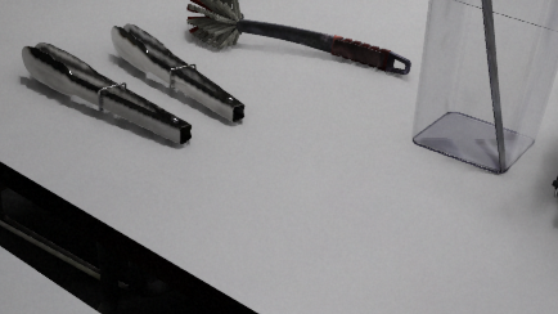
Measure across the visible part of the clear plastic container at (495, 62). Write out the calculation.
Actual size ≈ 12.1 cm
Opposite edges: (420, 71), (551, 88)
Apparent size = √((551 - 420)² + (88 - 71)²) = 132 px
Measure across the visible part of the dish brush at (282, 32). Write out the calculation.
Actual size ≈ 20.8 cm
Opposite edges: (186, 19), (369, 44)
Apparent size = √((369 - 186)² + (44 - 19)²) = 185 px
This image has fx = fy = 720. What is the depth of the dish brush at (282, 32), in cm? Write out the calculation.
Depth = focal length × actual size / apparent size = 720 × 20.8 / 185 = 81.0 cm
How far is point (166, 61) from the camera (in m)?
0.72
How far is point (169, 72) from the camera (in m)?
0.68
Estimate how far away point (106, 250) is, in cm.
116.7
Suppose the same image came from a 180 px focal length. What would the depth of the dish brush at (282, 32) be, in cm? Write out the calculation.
Depth = focal length × actual size / apparent size = 180 × 20.8 / 185 = 20.2 cm
